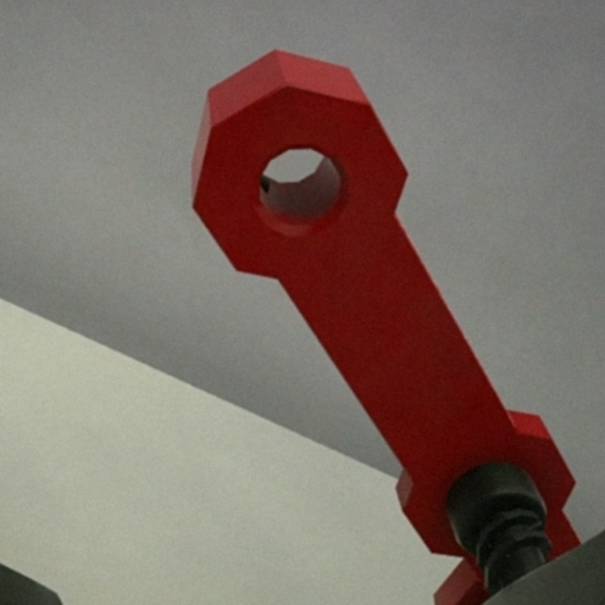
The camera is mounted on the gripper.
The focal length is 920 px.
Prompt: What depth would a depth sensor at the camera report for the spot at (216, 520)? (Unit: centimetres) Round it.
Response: Roughly 45cm.

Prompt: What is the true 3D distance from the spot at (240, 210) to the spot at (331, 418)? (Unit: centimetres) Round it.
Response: Roughly 47cm.

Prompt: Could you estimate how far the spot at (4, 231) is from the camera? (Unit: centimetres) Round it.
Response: Roughly 52cm.

